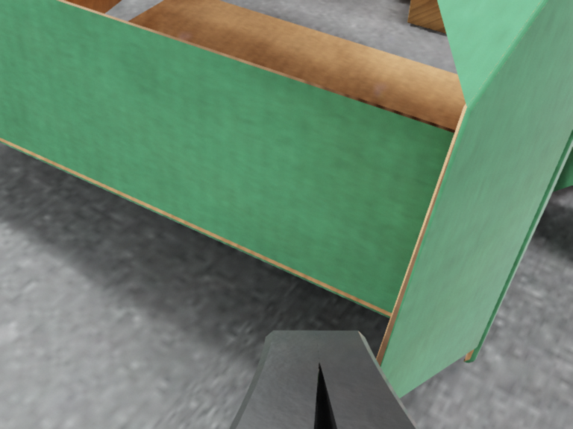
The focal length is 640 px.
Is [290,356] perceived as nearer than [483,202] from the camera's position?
Yes

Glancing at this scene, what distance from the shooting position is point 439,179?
89mm

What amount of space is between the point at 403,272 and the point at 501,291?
2.4 cm

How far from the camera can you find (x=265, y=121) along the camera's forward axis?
0.160 metres

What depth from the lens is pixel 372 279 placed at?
17.0 cm

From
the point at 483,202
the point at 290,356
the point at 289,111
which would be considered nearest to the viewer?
the point at 290,356

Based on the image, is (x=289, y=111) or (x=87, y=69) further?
(x=87, y=69)

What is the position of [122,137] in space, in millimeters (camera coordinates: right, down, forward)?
(-48, -23, 190)

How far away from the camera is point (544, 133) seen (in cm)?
11.7

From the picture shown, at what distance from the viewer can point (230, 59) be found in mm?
155

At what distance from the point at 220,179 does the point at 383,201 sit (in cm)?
4.9

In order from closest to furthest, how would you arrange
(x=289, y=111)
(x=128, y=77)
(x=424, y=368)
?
(x=424, y=368), (x=289, y=111), (x=128, y=77)

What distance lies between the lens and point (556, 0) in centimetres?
9.0

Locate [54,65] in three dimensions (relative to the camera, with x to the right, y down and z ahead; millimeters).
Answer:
(-68, -44, 188)

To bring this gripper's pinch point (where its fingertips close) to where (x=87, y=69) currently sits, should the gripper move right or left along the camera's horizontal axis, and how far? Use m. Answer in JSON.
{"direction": "left", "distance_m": 0.060}

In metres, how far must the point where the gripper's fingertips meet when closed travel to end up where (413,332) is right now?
0.025

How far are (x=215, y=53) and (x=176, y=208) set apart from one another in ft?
0.187

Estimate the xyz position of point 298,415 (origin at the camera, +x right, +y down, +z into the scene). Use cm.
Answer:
(0.1, 2.2, 6.9)

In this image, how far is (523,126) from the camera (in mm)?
105

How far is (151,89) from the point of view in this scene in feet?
0.569

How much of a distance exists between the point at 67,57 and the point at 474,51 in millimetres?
132

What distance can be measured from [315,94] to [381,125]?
0.017 m

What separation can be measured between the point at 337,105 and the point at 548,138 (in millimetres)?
47

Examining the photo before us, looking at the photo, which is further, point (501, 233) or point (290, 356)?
point (501, 233)

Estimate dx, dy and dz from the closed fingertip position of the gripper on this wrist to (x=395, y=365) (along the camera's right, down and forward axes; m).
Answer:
(0.015, 0.001, 0.017)

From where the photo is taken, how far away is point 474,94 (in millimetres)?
84
